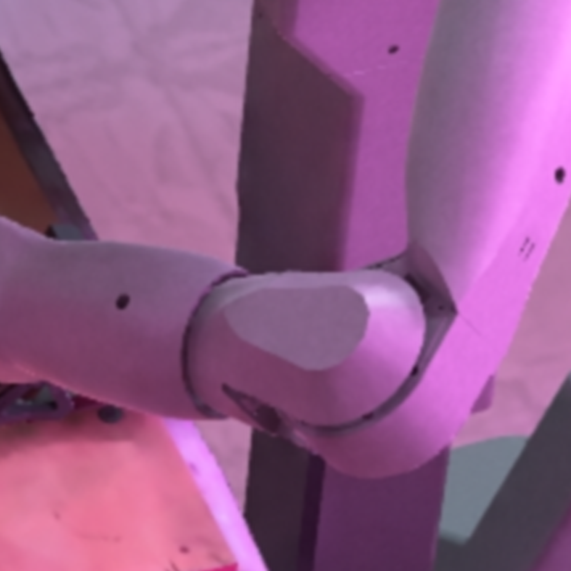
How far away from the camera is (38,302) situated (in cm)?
329.0

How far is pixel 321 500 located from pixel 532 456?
277 mm

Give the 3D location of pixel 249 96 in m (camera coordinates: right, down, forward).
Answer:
(-0.026, -0.140, 3.868)

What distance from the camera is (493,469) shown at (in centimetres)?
448.2

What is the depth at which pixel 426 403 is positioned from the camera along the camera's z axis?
10.283ft

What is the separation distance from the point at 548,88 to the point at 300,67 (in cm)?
58.3

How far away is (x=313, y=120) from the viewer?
12.291 ft

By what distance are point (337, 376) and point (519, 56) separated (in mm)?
232

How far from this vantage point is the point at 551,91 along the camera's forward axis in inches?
125.36

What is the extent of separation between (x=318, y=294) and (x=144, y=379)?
0.478 ft

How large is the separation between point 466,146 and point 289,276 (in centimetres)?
13.7

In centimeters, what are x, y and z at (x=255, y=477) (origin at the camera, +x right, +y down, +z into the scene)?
(-2.4, 15.2, 413.3)

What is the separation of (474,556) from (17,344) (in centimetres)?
105.9

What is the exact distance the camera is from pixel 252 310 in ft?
10.425

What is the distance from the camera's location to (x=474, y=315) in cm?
314.7

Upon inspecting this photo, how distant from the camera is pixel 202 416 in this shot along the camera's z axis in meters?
3.248

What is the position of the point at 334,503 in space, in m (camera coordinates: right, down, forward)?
(0.038, 0.169, 4.031)

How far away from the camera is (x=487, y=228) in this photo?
10.338 feet
